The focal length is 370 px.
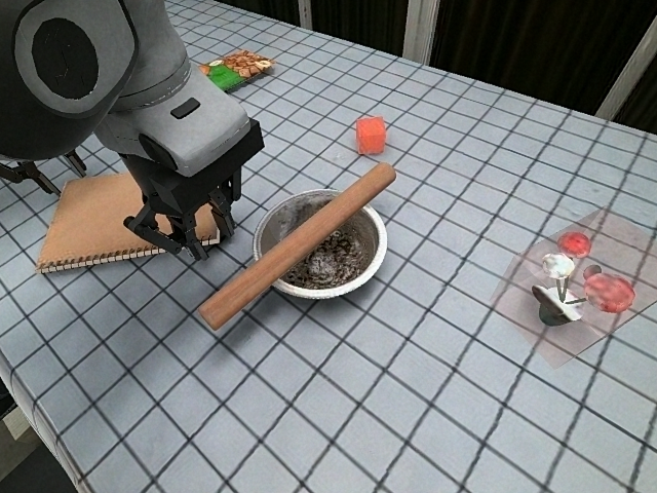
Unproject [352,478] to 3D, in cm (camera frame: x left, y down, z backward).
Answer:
(-1.9, 18.7, -30.1)

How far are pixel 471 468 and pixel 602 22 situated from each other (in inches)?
40.05

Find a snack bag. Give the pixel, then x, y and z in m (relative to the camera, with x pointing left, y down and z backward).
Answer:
(233, 70), at (0.163, -0.302, -0.630)

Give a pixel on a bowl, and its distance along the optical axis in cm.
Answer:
[375,249], 38.7 cm

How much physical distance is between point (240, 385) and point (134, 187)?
311 millimetres

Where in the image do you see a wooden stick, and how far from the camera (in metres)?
(313, 233), 0.356 metres

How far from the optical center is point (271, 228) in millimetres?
409

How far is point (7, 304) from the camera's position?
0.41 meters

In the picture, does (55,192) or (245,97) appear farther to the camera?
(245,97)

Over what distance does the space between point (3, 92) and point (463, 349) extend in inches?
14.62

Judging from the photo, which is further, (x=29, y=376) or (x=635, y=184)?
(x=635, y=184)

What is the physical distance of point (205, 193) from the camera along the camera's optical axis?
0.911 feet

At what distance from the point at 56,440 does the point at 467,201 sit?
0.50 metres

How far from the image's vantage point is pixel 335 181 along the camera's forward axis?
0.50m

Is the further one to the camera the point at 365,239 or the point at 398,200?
the point at 398,200

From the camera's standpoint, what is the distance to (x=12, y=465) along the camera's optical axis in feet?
3.08

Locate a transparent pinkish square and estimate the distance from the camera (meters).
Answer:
[572,271], 0.309 meters

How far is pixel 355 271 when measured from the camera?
40.6cm

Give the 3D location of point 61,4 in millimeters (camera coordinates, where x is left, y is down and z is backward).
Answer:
(113, -102, -152)

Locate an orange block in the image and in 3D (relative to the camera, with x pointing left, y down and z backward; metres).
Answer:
(375,142), at (-0.063, -0.142, -0.509)

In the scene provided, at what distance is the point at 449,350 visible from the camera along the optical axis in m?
0.36

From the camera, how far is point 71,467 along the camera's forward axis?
316 millimetres
